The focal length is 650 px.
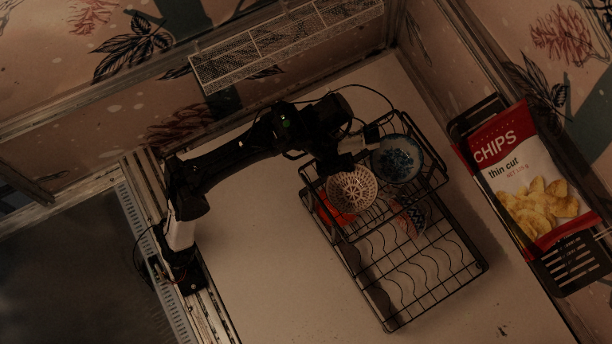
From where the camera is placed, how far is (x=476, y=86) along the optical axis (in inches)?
59.34

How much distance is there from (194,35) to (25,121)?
0.396 meters

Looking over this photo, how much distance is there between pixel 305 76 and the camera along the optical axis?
5.944 ft

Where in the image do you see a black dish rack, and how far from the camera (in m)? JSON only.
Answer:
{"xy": [463, 237], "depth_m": 1.559}

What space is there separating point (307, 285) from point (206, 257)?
0.864ft

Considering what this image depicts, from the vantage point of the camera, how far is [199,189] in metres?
1.206

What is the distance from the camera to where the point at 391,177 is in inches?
56.63

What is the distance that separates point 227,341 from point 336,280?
0.299 metres

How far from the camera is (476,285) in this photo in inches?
61.32

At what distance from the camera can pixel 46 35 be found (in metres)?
1.204

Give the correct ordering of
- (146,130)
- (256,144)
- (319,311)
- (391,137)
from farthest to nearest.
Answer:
(146,130)
(319,311)
(391,137)
(256,144)

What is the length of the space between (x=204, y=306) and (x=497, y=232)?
29.24 inches

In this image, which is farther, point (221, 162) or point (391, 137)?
point (391, 137)

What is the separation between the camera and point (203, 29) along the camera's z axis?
4.629ft

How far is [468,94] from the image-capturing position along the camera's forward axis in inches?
61.76

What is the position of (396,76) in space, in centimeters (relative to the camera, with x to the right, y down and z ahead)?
(24.4, -25.9, 175.3)

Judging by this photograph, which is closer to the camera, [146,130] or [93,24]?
[93,24]

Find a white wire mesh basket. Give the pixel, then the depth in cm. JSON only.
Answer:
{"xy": [378, 5], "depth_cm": 141.9}

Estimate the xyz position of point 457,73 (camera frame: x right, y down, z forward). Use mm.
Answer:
(365, -238, 1571)
